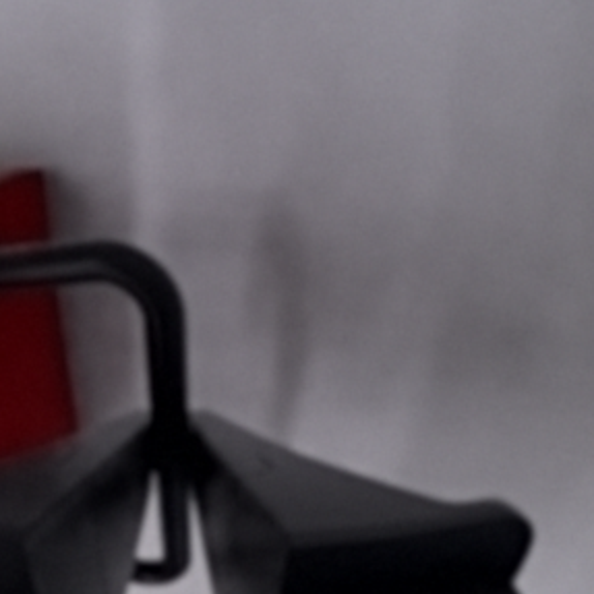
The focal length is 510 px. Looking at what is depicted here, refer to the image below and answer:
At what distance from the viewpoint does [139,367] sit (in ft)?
0.510

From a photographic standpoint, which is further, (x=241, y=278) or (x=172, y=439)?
(x=241, y=278)

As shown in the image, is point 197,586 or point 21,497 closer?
point 21,497

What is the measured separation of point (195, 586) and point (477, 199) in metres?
0.198

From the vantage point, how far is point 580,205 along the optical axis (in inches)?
4.43

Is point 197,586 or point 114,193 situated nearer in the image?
point 114,193

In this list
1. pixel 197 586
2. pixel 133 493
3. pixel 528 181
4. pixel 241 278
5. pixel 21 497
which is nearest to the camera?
pixel 21 497

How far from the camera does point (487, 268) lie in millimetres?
123

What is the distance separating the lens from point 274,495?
53 mm

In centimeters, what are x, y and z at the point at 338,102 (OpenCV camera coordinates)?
(1.1, -4.5, 11.3)

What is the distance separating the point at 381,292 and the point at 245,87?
0.061 metres

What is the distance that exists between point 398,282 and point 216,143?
5.8 centimetres

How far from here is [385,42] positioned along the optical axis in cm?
10.5

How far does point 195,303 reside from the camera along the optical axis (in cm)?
14.2

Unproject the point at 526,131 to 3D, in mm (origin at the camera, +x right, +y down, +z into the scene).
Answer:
(56, -38, 108)

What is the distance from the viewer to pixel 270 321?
5.52 inches

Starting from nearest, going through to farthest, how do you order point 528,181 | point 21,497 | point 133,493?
point 21,497, point 133,493, point 528,181

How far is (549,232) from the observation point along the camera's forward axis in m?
0.117

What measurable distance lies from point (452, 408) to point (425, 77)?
89mm

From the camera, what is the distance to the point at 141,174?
0.421ft

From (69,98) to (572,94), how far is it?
129 mm

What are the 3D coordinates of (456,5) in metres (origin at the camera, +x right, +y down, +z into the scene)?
(0.039, -0.064, 0.099)

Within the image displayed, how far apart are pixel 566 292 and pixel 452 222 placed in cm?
3.7
